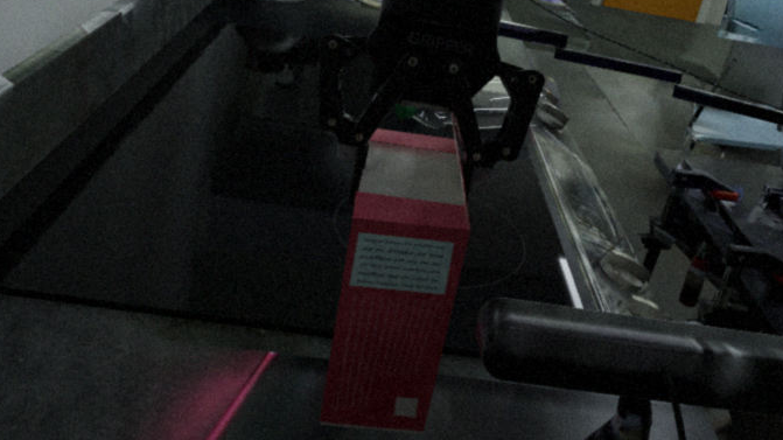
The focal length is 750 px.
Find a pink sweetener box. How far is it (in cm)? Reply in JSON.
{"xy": [384, 365], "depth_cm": 45.1}
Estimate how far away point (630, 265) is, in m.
0.800
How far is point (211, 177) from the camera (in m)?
0.812
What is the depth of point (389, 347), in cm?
44.5
